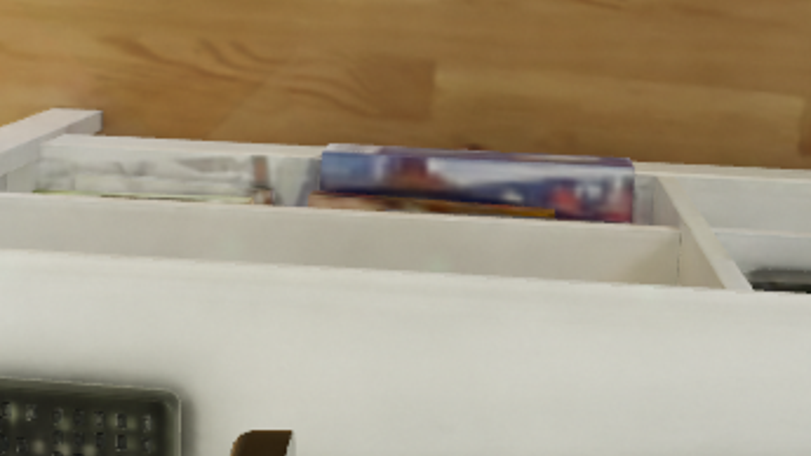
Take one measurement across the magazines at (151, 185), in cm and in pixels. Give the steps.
Physical size ≈ 17.5 cm
Edge pixels: (75, 179), (274, 196)
Size in the image = sqrt((274 - 75)^2 + (196 - 179)^2) = 200 px
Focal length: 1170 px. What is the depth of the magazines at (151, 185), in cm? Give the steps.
Depth = focal length * physical size / size in the image = 1170 * 17.5 / 200 = 102.4 cm
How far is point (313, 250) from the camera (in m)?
0.858
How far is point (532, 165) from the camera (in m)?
0.948
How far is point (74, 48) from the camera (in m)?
1.174
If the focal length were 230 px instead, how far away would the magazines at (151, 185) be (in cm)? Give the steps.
Depth = focal length * physical size / size in the image = 230 * 17.5 / 200 = 20.1 cm
